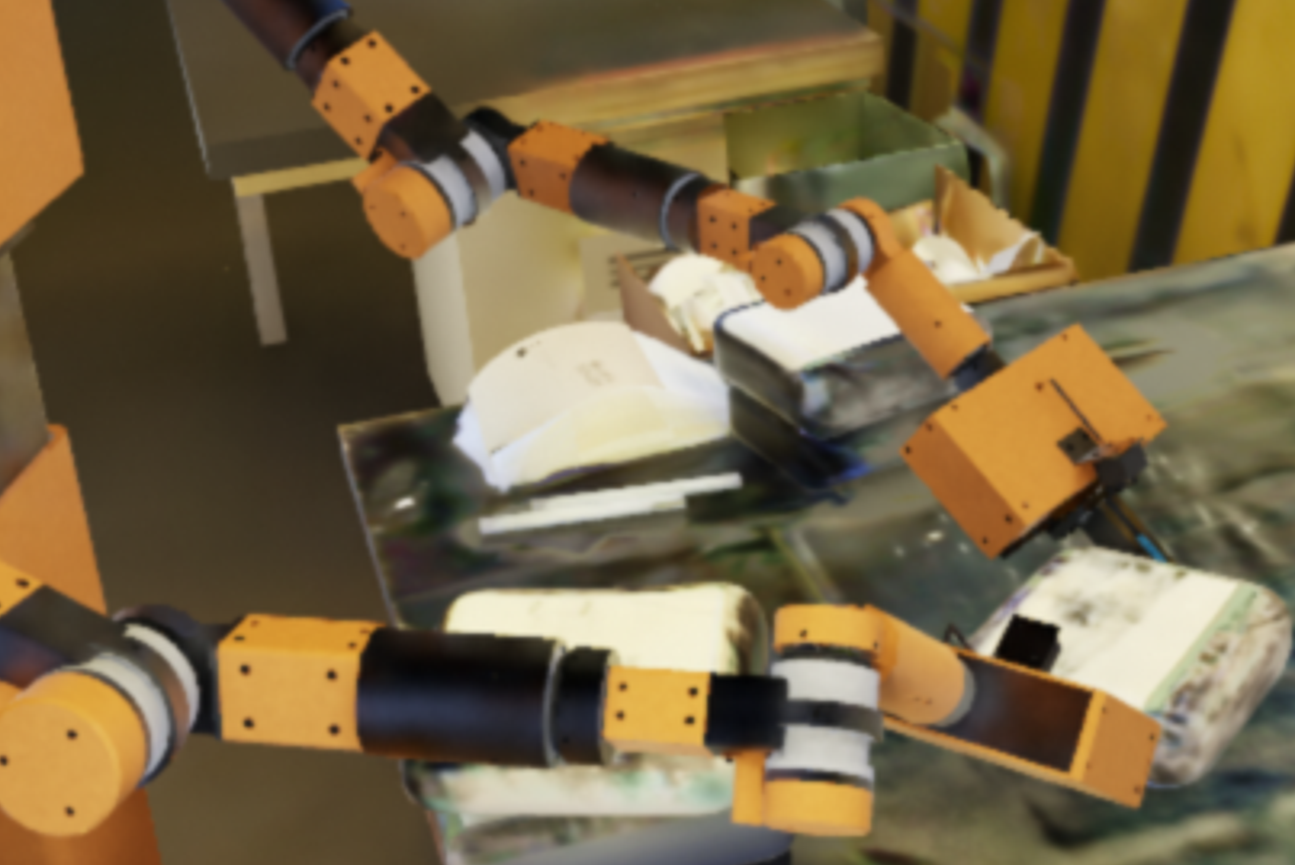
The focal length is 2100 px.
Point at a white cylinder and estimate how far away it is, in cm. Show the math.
Location: (705, 487)
Endpoints: (530, 507), (742, 479)
Size in pixels = √((742 − 530)² + (507 − 479)²) = 214 px
Real size ≈ 15.6 cm
Depth = focal length × real size / size in pixels = 2100 × 15.6 / 214 = 153.1 cm
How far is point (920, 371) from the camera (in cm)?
148.9
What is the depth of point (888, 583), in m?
1.399
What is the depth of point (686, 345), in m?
1.775
